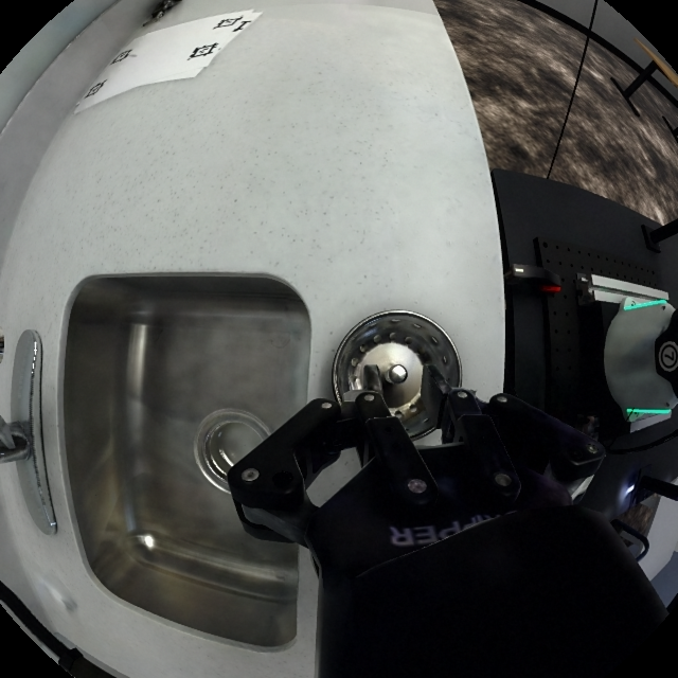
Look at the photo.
Between point (356, 374) and the white paper sheet at (184, 45), which is at greater depth? Use a full sentence.
Between point (356, 374) and the white paper sheet at (184, 45), the more distant from the lens is the white paper sheet at (184, 45).
Quick one: depth of the faucet base plate at (23, 361)? Use a full sentence.
The camera sees the faucet base plate at (23, 361) at a depth of 19.2 centimetres.
Estimate depth: point (162, 167). Use a full sentence.
Relative to the camera, point (162, 167) sits at a depth of 22.5 centimetres.
Now find how far the faucet base plate at (23, 361) is from the white paper sheet at (184, 45). Use a full sentence.
Measured in 3D, the distance from the white paper sheet at (184, 45) to the faucet base plate at (23, 361) is 49.9 centimetres.
distance from camera to point (384, 21)? Use a full sentence.
From where the picture was taken, point (384, 21) is about 25.4 centimetres away.
